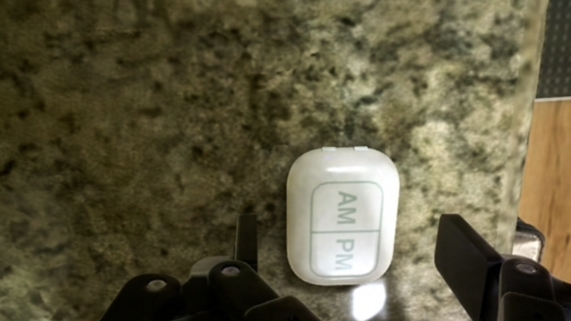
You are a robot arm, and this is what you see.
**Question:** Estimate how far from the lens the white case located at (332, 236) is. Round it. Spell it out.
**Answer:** eighteen centimetres

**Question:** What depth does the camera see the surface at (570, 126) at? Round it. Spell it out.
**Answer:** one hundred twenty-three centimetres

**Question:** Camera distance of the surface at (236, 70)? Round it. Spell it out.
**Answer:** seventeen centimetres

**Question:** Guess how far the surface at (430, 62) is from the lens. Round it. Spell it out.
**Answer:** eighteen centimetres

